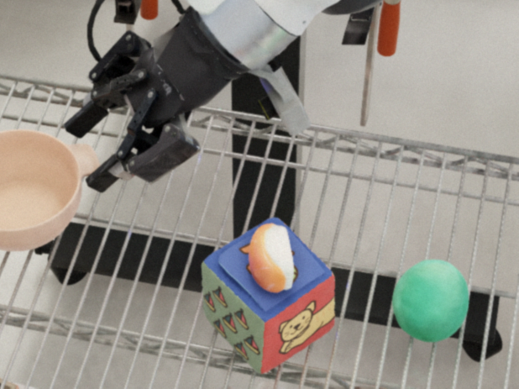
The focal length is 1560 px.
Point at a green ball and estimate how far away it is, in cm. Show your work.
Position in the image: (440, 308)
Endpoints: (430, 259), (430, 341)
Size in the image = 341 − 259 = 82 px
True size ≈ 6.7 cm
Depth = focal length × true size ÷ size in the image = 1560 × 6.7 ÷ 82 = 127.5 cm
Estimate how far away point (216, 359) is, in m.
1.33
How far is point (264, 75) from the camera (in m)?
1.35
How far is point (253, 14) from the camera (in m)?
1.29
